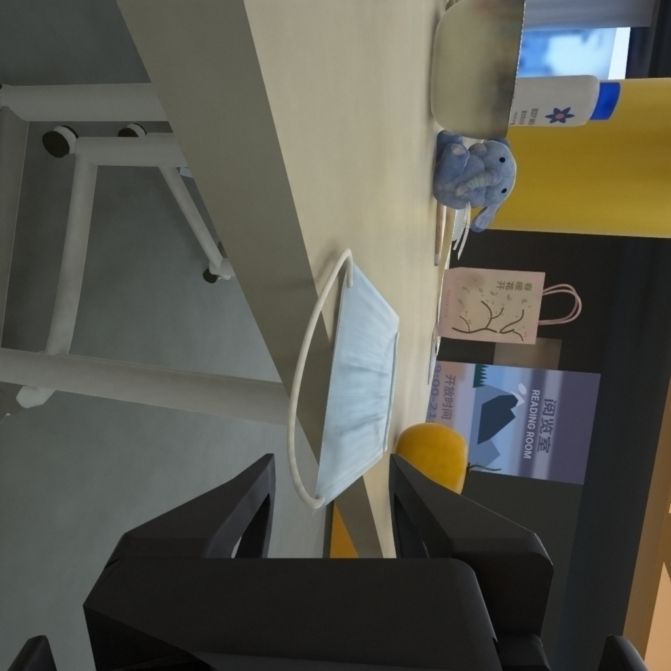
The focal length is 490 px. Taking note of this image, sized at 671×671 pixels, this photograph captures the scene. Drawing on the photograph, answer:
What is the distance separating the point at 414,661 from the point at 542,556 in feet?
0.114

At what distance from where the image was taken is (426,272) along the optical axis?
0.595m

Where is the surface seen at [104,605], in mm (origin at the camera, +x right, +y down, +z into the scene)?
(-40, 47, 84)

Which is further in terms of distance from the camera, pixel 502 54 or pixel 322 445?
pixel 502 54

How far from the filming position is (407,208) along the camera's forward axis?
0.343 meters

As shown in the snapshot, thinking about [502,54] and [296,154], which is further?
[502,54]

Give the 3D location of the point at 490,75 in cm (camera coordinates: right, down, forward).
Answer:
(11.7, -19.7, 36.9)

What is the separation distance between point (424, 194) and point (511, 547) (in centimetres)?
40.9

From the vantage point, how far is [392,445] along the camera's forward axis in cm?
40.8

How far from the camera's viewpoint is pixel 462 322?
99.8 centimetres

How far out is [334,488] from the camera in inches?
7.41

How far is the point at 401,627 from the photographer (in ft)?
0.261

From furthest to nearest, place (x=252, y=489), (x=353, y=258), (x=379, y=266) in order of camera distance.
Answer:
(x=379, y=266) → (x=353, y=258) → (x=252, y=489)

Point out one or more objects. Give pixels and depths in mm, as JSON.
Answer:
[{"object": "pink paper gift bag", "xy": [468, 302], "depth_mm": 991}, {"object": "white bottle", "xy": [576, 94], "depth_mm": 597}, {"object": "blue plush toy", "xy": [470, 185], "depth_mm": 506}, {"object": "blue face mask", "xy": [368, 402], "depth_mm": 245}, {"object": "bowl", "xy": [485, 63], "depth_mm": 366}]

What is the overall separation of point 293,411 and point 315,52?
0.296 feet

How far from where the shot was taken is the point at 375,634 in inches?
3.10

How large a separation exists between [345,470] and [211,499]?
0.096 meters

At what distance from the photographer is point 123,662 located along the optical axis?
8.7 centimetres
